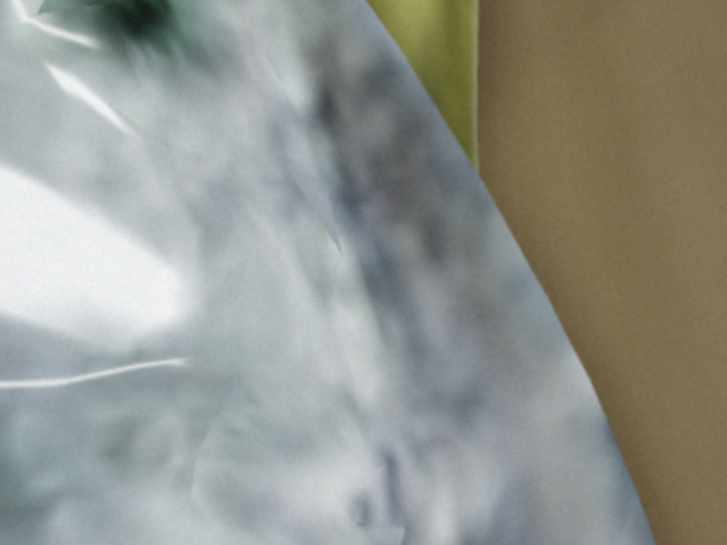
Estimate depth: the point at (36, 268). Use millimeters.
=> 112 millimetres
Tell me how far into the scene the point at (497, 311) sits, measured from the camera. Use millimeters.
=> 128 millimetres
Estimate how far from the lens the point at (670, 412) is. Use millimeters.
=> 151 millimetres
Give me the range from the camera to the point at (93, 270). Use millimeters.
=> 113 millimetres
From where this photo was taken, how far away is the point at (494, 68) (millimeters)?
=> 166 millimetres
